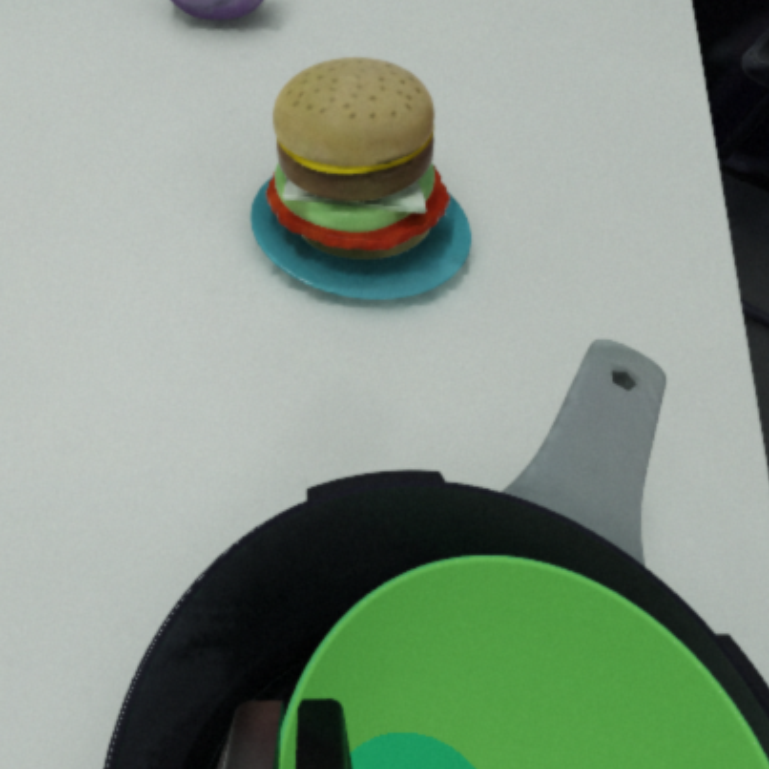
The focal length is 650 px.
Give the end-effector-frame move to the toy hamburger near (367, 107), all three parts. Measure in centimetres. Head 2.1 cm right, 16.1 cm up and 15.2 cm forward.
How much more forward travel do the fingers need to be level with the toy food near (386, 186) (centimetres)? The toy food near (386, 186): 16.4 cm.
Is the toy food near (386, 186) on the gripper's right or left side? My answer: right.
